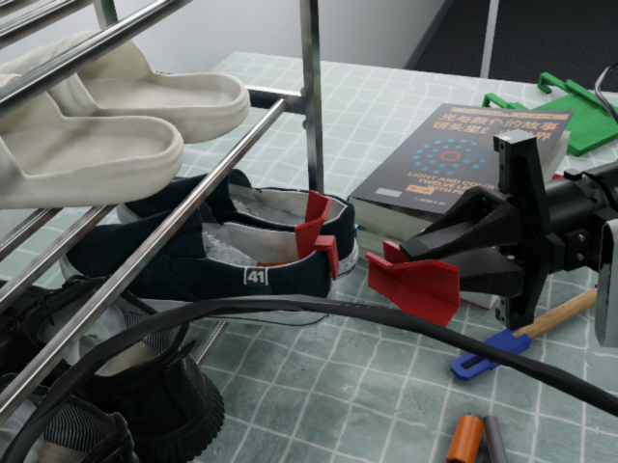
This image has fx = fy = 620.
Query: Check if pixel (530,445) is closer to camera than the heel guide seen at (436,302). (Y/N)
Result: N
Query: camera-to-pixel (585,140) minus camera-to-pixel (10,250) in mm? Leave out the unit.
Result: 494
Query: Depth to the metal shoe rack seen at (144,253), please. [mm] Leave out the unit.
Result: 414
Query: So how far away from us is pixel (280,296) in this picture in mm? Leave out the unit.
Result: 132
Query: I want to know how far pixel (380,223) is from the camera. [mm] Leave out the unit.
Result: 678
